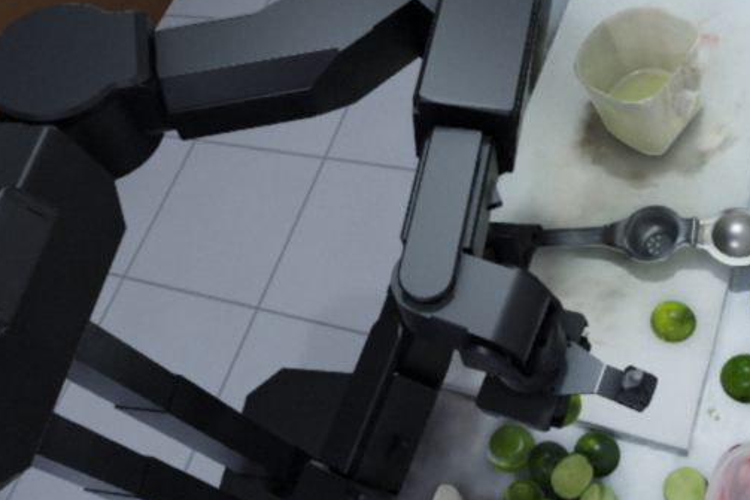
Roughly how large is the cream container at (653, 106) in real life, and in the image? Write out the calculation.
Actual size ≈ 15.0 cm
Edge pixels: (593, 29), (696, 113)
Size in pixels = √((696 - 593)² + (113 - 29)²) = 133 px
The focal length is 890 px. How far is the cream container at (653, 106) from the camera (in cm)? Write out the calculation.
Distance from the camera = focal length · actual size / size in pixels = 890 · 15.0 / 133 = 100.4 cm
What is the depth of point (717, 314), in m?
0.904
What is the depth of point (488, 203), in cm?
71.5
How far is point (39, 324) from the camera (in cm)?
66.5
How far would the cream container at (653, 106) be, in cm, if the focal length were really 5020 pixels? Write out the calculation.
Distance from the camera = focal length · actual size / size in pixels = 5020 · 15.0 / 133 = 566.2 cm
